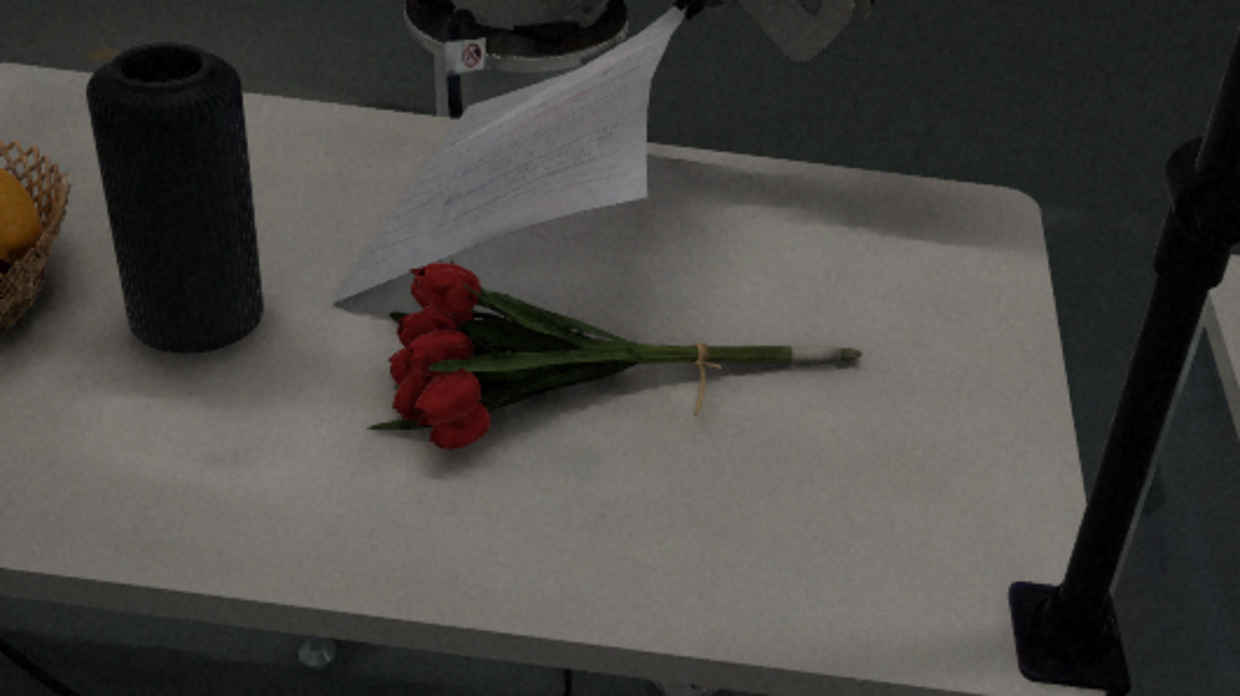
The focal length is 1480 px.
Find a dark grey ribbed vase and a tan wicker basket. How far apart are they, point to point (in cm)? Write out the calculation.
Dark grey ribbed vase: pixel (192, 166), depth ≈ 97.2 cm
Tan wicker basket: pixel (29, 276), depth ≈ 104.6 cm
Difference in the image plane ≈ 16.0 cm
Depth difference = 104.6 − 97.2 = 7.4 cm
Straight-line distance = √(difference in the image plane² + depth difference²) = √(16.0² + 7.4²) = 17.6 cm
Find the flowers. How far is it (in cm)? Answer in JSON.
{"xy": [428, 363], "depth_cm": 97.9}
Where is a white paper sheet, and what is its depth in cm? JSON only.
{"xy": [535, 148], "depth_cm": 114.4}
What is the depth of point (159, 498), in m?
0.94
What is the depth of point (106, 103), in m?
0.95
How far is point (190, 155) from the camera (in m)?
0.97
